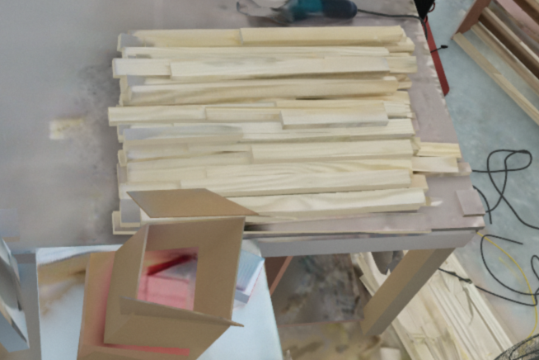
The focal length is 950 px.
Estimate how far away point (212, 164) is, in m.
2.22
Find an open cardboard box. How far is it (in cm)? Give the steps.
Location: (181, 294)
Edges: (84, 291), (234, 294)
Apparent size = √((234 - 84)² + (294 - 291)²) = 150 px
Physical size ≈ 30.3 cm
Depth = focal length × physical size / apparent size = 950 × 30.3 / 150 = 191.9 cm
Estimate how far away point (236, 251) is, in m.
1.95
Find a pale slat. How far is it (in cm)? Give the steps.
Location: (220, 73)
Edges: (169, 71), (388, 67)
Apparent size = √((388 - 169)² + (71 - 67)²) = 219 px
Physical size ≈ 56.4 cm
Depth = focal length × physical size / apparent size = 950 × 56.4 / 219 = 244.7 cm
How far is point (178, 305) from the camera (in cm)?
193.8
